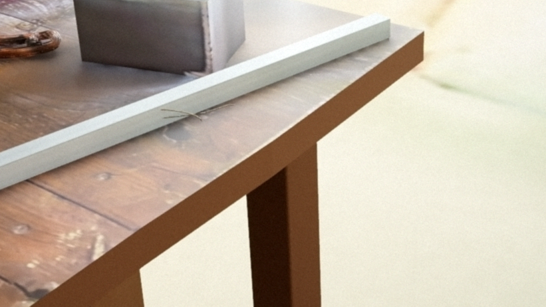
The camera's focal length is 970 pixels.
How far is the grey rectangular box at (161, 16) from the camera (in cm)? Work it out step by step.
Physical size ≈ 15.1 cm
Edges: (74, 10), (244, 23)
Size in pixels = √((244 − 74)² + (23 − 10)²) = 170 px
Depth = focal length × physical size ÷ size in pixels = 970 × 15.1 ÷ 170 = 86.2 cm
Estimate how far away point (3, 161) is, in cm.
68.6
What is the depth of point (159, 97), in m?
0.756
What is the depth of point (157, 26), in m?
0.819
